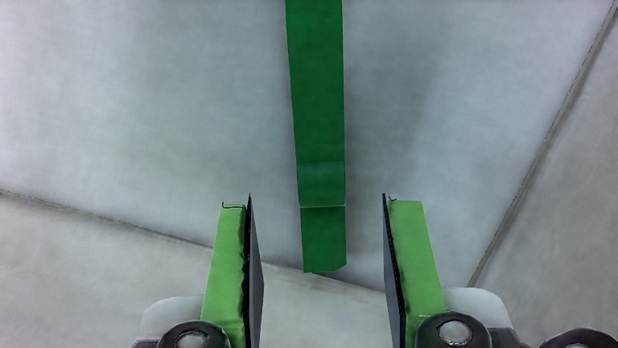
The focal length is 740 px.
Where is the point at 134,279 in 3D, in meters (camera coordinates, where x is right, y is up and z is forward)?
(-0.056, -0.034, 0.240)

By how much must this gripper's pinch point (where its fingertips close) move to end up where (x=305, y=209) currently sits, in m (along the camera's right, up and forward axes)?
(-0.004, 0.004, 0.065)

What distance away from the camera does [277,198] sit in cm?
25.0

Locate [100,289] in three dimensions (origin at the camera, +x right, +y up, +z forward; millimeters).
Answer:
(-65, -36, 232)

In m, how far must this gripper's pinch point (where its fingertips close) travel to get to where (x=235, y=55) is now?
0.085

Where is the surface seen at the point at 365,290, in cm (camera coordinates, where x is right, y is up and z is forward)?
(2.0, -4.1, 26.3)

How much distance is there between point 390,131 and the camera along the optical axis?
24.0 centimetres

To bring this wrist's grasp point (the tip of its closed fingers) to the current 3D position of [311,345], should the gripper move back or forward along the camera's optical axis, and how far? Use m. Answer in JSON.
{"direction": "forward", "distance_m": 0.073}

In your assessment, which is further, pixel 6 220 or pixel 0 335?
pixel 6 220

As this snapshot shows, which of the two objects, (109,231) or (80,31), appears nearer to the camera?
(80,31)

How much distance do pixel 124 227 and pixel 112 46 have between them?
0.063m

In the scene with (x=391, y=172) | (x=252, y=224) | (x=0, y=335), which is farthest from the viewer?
(x=391, y=172)

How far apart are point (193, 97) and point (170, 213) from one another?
4.3cm

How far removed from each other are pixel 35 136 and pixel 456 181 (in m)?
0.139

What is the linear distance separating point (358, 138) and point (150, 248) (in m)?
0.079

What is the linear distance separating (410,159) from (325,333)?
0.208 feet

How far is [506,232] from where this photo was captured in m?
0.255

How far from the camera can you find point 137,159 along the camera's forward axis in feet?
0.800

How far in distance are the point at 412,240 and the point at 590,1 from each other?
118 mm

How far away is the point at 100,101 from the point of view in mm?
235

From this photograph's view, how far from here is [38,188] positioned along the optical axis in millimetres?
248

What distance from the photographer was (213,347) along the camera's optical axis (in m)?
0.120

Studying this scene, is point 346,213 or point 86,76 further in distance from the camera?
point 346,213

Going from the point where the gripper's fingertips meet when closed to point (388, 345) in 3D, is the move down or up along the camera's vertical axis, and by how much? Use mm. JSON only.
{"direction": "down", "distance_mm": 42}

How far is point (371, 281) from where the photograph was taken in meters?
0.265

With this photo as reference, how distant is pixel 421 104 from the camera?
0.236m

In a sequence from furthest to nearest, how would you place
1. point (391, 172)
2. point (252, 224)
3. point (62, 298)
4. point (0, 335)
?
point (391, 172)
point (62, 298)
point (0, 335)
point (252, 224)
